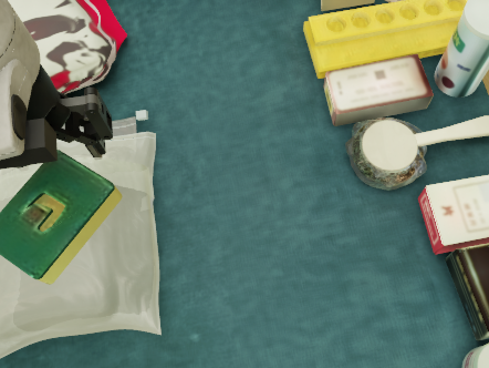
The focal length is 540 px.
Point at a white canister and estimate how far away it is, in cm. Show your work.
Pixel: (461, 50)
Edge pixels: (445, 48), (487, 69)
Size in the image = sqrt((487 - 445)**2 + (69 - 48)**2) = 47 px
Physical size ~ 5.3 cm
Distance = focal length * physical size / size in the image = 540 * 5.3 / 47 = 60.9 cm
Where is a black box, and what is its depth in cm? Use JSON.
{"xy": [482, 282], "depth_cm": 54.1}
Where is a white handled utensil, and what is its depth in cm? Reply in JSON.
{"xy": [385, 143], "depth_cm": 60.8}
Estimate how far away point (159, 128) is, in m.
0.648
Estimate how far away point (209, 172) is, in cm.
62.9
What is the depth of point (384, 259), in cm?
59.4
